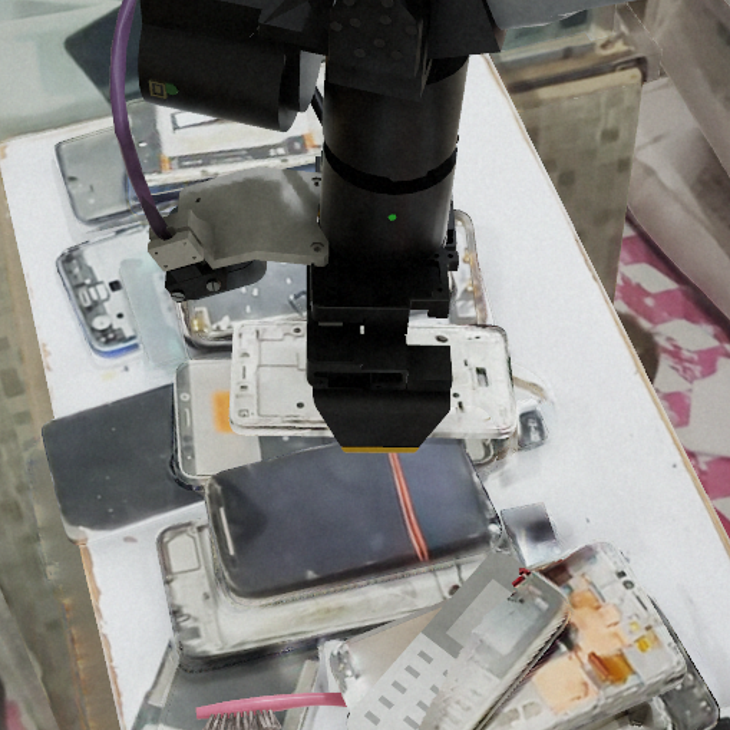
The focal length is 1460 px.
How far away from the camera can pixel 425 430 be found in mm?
651

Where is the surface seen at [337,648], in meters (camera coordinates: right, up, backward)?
(-0.012, -0.126, -0.647)

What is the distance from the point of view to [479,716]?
24.43 inches

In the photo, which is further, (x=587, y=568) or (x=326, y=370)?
(x=587, y=568)

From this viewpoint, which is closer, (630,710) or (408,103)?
(408,103)

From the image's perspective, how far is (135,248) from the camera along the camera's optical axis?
0.810 metres

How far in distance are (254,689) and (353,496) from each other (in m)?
0.103

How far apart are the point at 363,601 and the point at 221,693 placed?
79 millimetres

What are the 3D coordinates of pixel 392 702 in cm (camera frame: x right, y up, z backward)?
(1.2, -14.4, -62.4)

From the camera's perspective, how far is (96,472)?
0.730 meters

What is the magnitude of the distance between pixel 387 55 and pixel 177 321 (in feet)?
0.979

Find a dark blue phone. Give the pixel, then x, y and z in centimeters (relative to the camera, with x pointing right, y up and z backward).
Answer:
(300, 547), at (-3.0, -8.6, -68.9)

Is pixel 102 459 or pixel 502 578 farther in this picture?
pixel 102 459

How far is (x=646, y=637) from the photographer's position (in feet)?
2.137

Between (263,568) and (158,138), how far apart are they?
27.7 cm

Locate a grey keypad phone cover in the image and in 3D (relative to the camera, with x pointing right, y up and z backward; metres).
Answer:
[461, 686], at (0.041, -0.139, -0.628)

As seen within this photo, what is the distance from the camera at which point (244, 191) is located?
65.7 centimetres

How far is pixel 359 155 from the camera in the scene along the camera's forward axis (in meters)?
0.587

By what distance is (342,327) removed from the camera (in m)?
0.633
